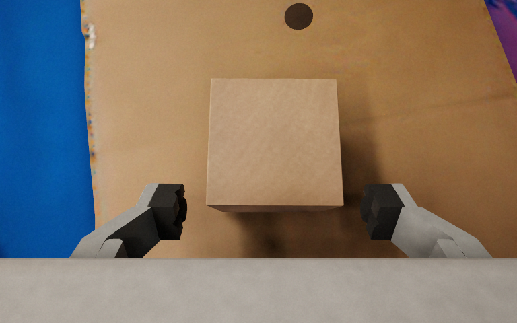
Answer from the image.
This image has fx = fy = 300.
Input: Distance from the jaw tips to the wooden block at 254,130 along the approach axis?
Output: approx. 0.6 inches
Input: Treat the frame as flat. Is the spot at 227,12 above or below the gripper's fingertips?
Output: above
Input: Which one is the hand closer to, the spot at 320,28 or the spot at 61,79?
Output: the spot at 320,28
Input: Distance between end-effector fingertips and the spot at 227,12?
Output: approx. 6.0 inches
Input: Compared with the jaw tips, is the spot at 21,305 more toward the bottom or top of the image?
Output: bottom
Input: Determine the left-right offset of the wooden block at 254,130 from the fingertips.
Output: 0.3 inches to the left
